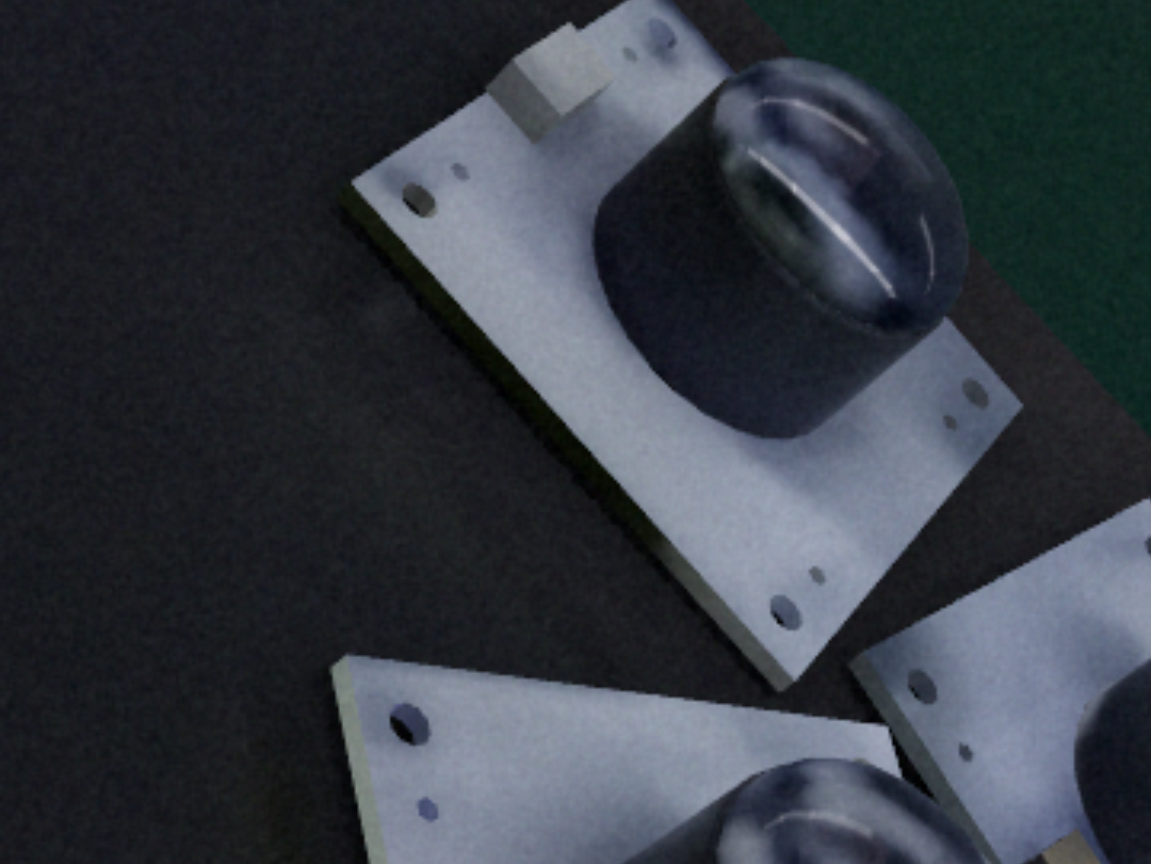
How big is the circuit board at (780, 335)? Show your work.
True span: about 4.2 cm
Edge pixels: (527, 51), (936, 509)
Apparent span = sqrt((936 - 527)^2 + (509 - 51)^2) = 614 px
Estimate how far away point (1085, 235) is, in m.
0.345
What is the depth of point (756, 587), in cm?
16.8
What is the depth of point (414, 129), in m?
0.172
